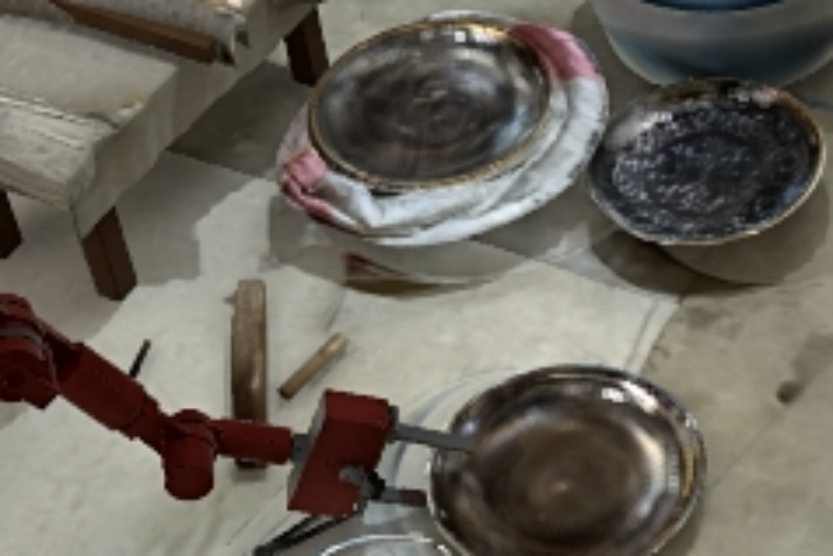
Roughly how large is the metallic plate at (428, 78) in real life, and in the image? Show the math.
Real span ≈ 32.3 cm
Edges: (311, 101), (553, 101)
Span in pixels = 553 − 311 = 242 px
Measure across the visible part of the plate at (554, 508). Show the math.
Real span ≈ 32.5 cm
Edges: (427, 473), (707, 473)
Span in pixels = 707 − 427 = 280 px
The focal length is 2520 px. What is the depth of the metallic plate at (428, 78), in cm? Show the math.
Depth = focal length × real span / span in pixels = 2520 × 32.3 / 242 = 336.3 cm
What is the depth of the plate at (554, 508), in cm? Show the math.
Depth = focal length × real span / span in pixels = 2520 × 32.5 / 280 = 292.5 cm
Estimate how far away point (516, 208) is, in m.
3.181
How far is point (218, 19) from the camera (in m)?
3.139
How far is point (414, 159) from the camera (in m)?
3.265
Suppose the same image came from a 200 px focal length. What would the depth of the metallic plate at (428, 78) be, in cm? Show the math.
Depth = focal length × real span / span in pixels = 200 × 32.3 / 242 = 26.7 cm
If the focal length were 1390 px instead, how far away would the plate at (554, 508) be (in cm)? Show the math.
Depth = focal length × real span / span in pixels = 1390 × 32.5 / 280 = 161.3 cm
